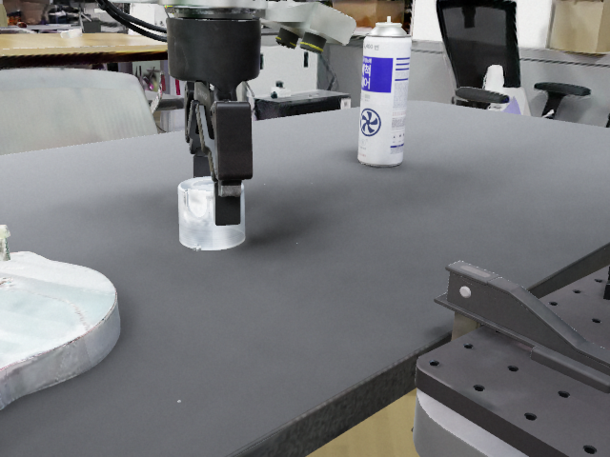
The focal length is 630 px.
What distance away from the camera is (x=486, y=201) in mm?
703

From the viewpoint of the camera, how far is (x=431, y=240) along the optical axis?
58.3 centimetres

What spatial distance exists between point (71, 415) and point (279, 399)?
108 mm

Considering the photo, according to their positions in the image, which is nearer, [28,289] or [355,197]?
[28,289]

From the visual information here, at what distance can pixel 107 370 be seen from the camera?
0.367m

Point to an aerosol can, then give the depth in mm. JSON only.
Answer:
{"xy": [387, 123], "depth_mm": 812}

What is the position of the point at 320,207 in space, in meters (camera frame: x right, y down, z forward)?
(0.017, -0.023, 0.670)

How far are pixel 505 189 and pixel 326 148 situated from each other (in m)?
0.292

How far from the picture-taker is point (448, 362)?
35.1cm

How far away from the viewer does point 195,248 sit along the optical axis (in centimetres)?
54.8

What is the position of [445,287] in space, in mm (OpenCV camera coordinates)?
(108, 45, 487)

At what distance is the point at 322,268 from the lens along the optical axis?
516mm

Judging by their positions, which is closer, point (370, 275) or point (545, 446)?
point (545, 446)

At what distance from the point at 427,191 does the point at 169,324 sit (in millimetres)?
403

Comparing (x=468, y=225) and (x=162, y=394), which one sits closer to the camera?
(x=162, y=394)

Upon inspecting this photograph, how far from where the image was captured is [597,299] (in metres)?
0.428

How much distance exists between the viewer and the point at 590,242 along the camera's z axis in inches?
23.12

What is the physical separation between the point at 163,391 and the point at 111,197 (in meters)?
0.381
